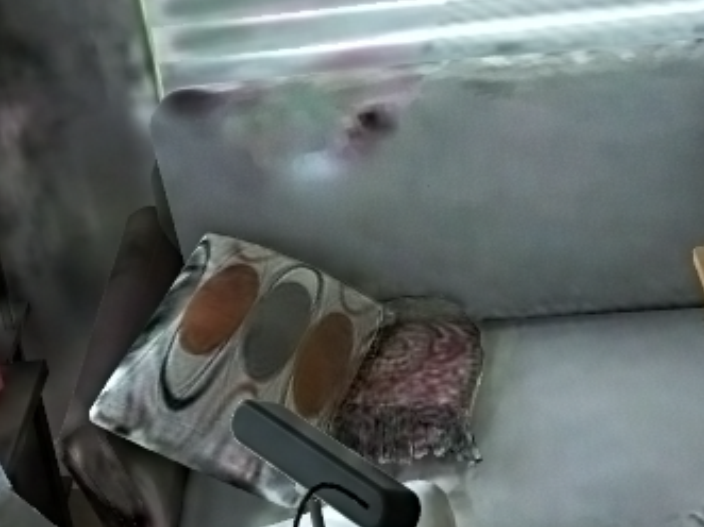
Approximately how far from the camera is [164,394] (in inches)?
113.43

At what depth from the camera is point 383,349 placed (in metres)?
3.19

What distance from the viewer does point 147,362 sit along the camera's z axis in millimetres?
2920

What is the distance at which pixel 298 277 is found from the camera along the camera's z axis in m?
3.15

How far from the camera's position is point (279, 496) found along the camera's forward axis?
112.79 inches

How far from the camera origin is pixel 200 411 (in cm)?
287.4

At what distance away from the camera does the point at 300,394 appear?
9.674 ft

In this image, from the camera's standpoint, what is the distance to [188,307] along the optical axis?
3.02 m

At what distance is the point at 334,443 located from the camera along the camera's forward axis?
1.44m
